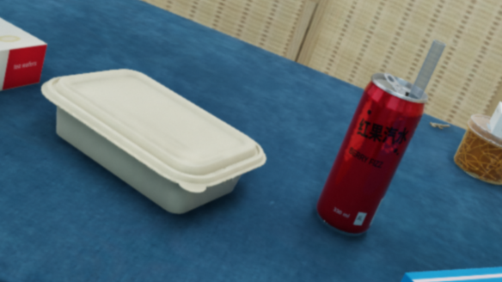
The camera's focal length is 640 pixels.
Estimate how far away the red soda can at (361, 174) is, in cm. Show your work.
Real size ≈ 15.4 cm
Opposite edges: (337, 231), (403, 79)
Size in pixels = √((403 − 337)² + (231 − 79)²) = 166 px
Depth = focal length × real size ÷ size in pixels = 640 × 15.4 ÷ 166 = 59.4 cm
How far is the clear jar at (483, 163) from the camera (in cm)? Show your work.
Real size ≈ 5.3 cm
Opposite edges: (477, 178), (493, 143)
Size in pixels = √((493 − 477)² + (178 − 143)²) = 38 px
Depth = focal length × real size ÷ size in pixels = 640 × 5.3 ÷ 38 = 89.3 cm
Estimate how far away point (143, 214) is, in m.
0.53
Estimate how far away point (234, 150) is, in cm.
56.4
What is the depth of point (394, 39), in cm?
153.1
